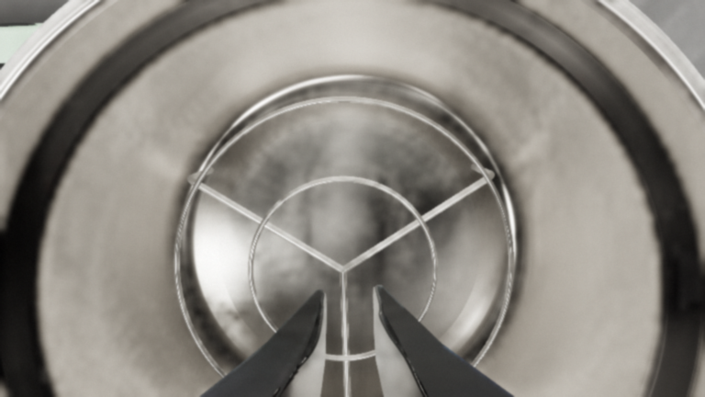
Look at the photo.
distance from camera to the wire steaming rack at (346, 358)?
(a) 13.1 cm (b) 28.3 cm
a
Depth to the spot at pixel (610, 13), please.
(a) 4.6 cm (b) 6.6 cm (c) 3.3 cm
b
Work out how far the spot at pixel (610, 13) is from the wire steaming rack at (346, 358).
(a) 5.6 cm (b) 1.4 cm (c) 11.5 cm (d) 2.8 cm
c
